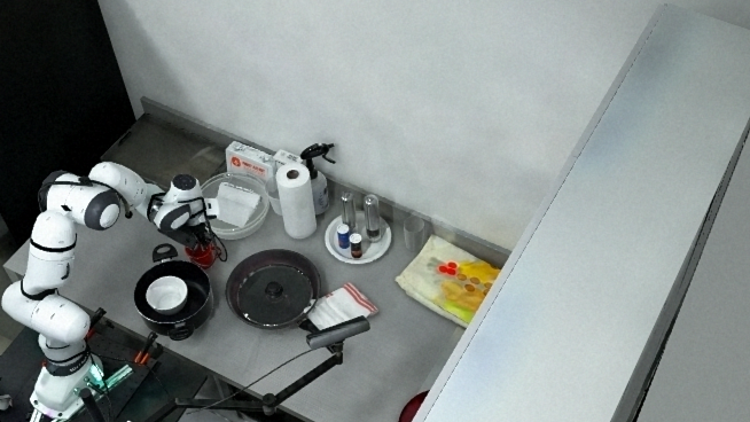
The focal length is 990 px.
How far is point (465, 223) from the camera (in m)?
3.311
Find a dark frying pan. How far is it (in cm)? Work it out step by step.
Pixel: (234, 284)
Endpoints: (226, 285), (319, 292)
Size in pixels = √((319 - 226)² + (292 - 285)²) = 93 px
Actual size ≈ 30.8 cm
Distance from the camera = focal length × actual size / size in pixels = 990 × 30.8 / 93 = 327.9 cm
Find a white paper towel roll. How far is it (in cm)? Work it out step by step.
Pixel: (302, 205)
Endpoints: (279, 202), (312, 198)
Size in pixels = √((312 - 279)² + (202 - 198)²) = 33 px
Actual size ≈ 11.0 cm
Distance from the camera = focal length × actual size / size in pixels = 990 × 11.0 / 33 = 330.0 cm
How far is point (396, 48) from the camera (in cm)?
283.7
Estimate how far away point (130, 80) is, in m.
3.665
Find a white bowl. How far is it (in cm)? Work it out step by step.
Pixel: (164, 289)
Endpoints: (153, 309), (182, 281)
Size in pixels = √((182 - 153)² + (309 - 281)²) = 40 px
Actual size ≈ 13.6 cm
Distance from the camera = focal length × actual size / size in pixels = 990 × 13.6 / 40 = 336.6 cm
